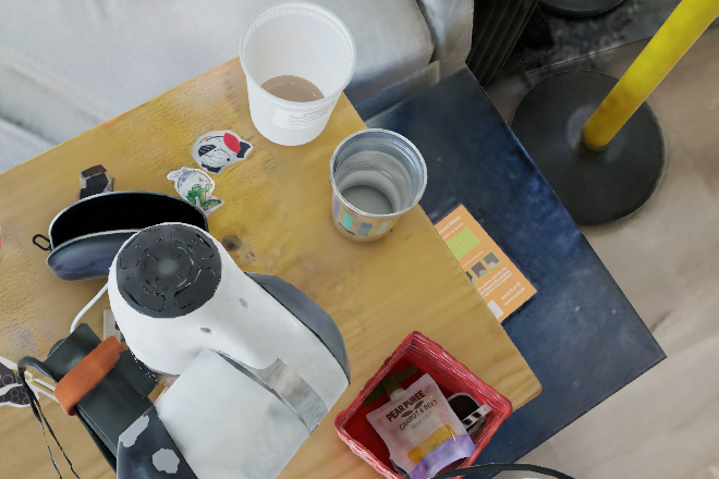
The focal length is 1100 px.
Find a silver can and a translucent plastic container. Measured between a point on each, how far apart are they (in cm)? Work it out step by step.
Silver can: at (368, 195), depth ≈ 123.4 cm
Translucent plastic container: at (276, 48), depth ≈ 119.5 cm
Offset in the image plane ≈ 18.3 cm
Depth offset = 123.4 − 119.5 = 3.9 cm
Total distance = √(offset in the image plane² + depth offset²) = √(18.3² + 3.9²) = 18.7 cm
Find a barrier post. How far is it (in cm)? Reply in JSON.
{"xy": [570, 113], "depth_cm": 232.7}
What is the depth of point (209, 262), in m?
0.726
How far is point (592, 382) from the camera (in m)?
1.804
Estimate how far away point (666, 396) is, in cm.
226.0
